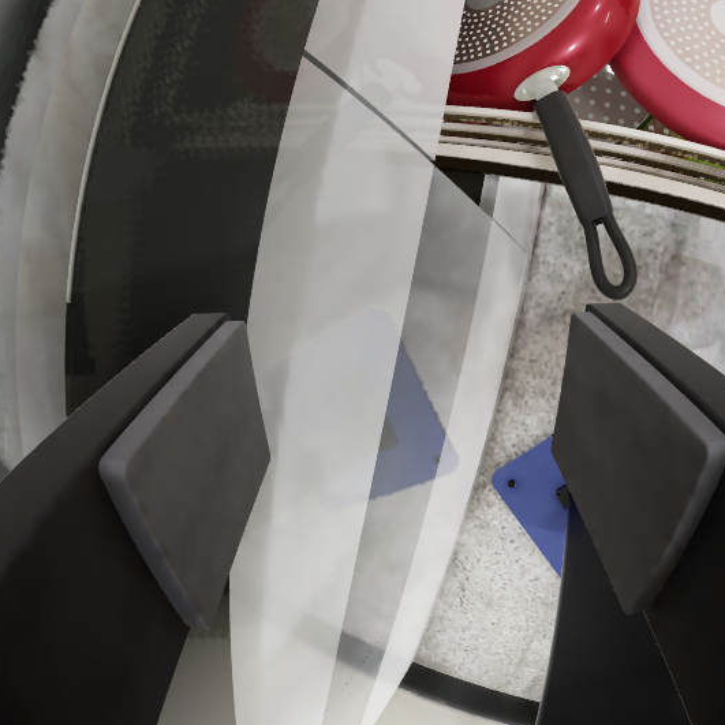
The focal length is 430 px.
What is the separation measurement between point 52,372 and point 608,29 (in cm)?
37.2

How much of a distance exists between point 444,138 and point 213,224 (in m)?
0.322

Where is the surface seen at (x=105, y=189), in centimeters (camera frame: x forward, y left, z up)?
(6.5, 4.8, 3.0)

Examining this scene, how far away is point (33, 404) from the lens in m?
0.081

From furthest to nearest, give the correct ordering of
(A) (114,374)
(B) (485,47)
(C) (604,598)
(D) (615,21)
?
1. (C) (604,598)
2. (B) (485,47)
3. (D) (615,21)
4. (A) (114,374)

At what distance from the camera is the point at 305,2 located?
0.284ft

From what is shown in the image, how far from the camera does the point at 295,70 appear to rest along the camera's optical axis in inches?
3.75

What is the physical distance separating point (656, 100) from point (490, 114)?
13.3 cm

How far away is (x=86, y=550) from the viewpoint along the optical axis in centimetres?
3.0

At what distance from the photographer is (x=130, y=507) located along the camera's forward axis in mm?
35

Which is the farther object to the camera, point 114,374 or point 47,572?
point 114,374

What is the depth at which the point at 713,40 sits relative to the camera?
18.6 cm

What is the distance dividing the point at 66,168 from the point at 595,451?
0.337ft

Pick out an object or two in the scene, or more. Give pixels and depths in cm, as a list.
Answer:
- red frying pan (516,43): 25.1 cm

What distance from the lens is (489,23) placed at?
10.69 inches

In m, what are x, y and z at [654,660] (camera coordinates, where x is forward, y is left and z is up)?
(0.274, -0.262, -0.292)

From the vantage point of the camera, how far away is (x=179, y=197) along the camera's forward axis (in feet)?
0.265
